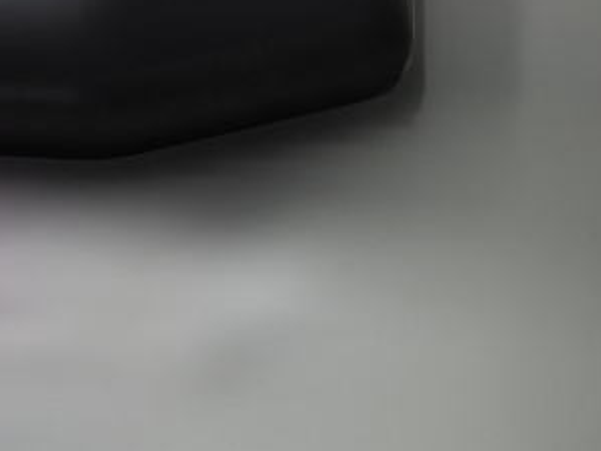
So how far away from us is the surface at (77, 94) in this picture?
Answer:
68.4cm
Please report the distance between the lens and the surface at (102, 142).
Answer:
68.6cm
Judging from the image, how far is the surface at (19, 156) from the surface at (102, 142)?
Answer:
1.2cm
